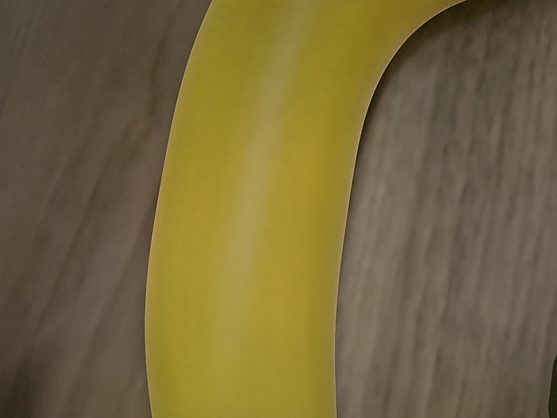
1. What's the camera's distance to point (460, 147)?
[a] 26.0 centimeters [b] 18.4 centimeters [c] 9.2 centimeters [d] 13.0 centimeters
d
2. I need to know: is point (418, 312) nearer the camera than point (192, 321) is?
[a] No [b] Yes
a
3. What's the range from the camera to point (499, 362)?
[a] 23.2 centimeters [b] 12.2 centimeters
b
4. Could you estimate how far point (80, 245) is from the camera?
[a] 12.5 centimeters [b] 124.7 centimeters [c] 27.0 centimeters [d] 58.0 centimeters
a
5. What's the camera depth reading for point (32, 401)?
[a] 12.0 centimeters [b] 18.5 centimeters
a
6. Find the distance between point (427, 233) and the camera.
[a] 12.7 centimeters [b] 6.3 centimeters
a
